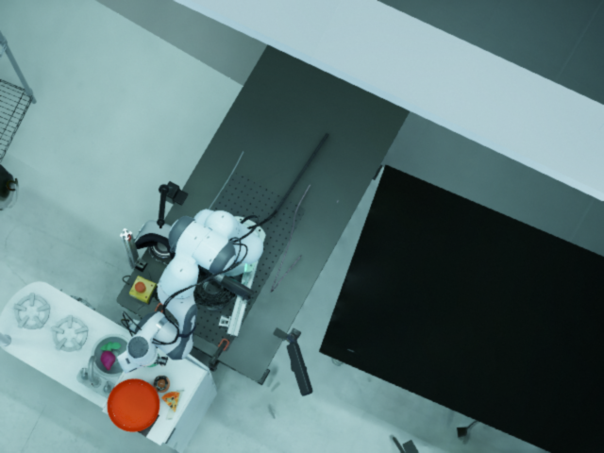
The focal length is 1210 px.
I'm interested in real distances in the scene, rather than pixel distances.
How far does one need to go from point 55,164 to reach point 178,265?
1757 millimetres

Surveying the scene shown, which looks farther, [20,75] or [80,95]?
[80,95]

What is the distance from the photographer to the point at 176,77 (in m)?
5.345

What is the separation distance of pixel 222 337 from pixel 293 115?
0.883 metres

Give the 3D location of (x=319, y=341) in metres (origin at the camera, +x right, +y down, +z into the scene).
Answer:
(0.073, 0.482, 5.090)

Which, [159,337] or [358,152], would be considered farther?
[358,152]

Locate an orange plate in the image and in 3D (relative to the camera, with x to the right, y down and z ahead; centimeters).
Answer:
[125, 403], at (-60.9, 61.3, 419.1)

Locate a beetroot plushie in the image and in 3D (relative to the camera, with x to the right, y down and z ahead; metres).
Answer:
[110, 357], at (-0.723, 0.495, 4.583)

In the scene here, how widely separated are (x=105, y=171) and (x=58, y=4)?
2.654 ft

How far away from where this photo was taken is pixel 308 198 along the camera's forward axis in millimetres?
4498

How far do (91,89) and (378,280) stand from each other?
1697 mm

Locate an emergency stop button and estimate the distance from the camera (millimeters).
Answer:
(141,285), 4299 millimeters

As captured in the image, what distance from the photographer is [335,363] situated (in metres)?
5.042

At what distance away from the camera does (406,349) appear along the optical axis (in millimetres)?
4386

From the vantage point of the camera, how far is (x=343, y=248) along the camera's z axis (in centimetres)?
518.6

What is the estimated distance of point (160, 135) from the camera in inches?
207.90

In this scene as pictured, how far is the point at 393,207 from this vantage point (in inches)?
177.43

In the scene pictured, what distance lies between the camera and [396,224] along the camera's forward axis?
4492 millimetres

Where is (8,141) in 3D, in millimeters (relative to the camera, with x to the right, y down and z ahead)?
(-1237, -361, 5110)

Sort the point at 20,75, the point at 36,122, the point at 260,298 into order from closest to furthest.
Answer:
1. the point at 260,298
2. the point at 20,75
3. the point at 36,122
